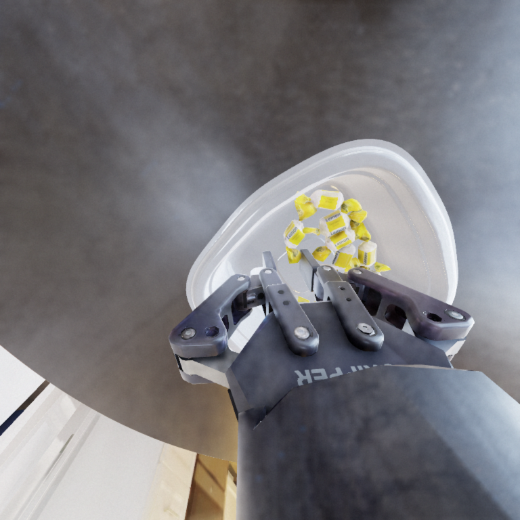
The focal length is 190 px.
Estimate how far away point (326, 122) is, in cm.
13.4
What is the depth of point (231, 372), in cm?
6.6
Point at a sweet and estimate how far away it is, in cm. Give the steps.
Position in the image: (305, 210)
Edges: (288, 258), (306, 203)
Span in pixels = √((306 - 288)² + (258 - 203)²) = 58 px
Physical span ≈ 4.6 cm
Distance from the camera = focal length × physical span / span in pixels = 190 × 4.6 / 58 = 15.1 cm
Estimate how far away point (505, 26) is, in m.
0.116
